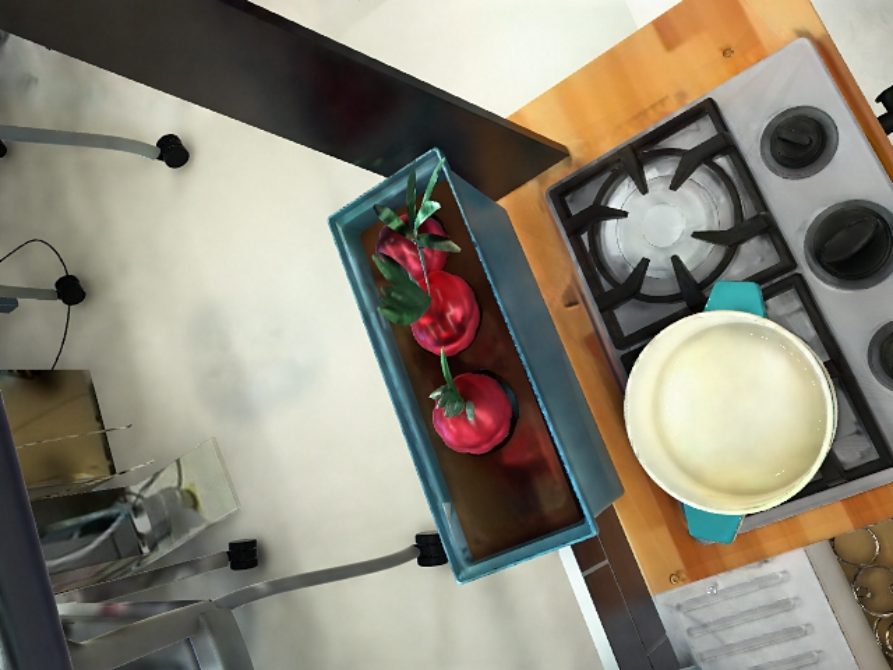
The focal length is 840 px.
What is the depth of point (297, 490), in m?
1.553
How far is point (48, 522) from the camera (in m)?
1.544
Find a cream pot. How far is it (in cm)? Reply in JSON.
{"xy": [740, 426], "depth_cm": 56.0}
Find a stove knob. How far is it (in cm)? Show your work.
Location: (794, 144)
Endpoints: (798, 116), (798, 168)
Size in the image = 168 - 116 = 52 px
True size ~ 3.4 cm
Distance = focal length * true size / size in the image = 840 * 3.4 / 52 = 54.9 cm
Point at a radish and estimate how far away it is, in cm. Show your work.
Location: (462, 408)
Endpoints: (443, 439), (484, 375)
Size in the image = sqrt((484 - 443)**2 + (439 - 375)**2) = 76 px
True size ~ 4.7 cm
Distance = focal length * true size / size in the image = 840 * 4.7 / 76 = 51.9 cm
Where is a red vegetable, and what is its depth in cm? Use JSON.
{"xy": [445, 307], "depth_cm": 53.1}
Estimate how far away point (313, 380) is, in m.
1.543
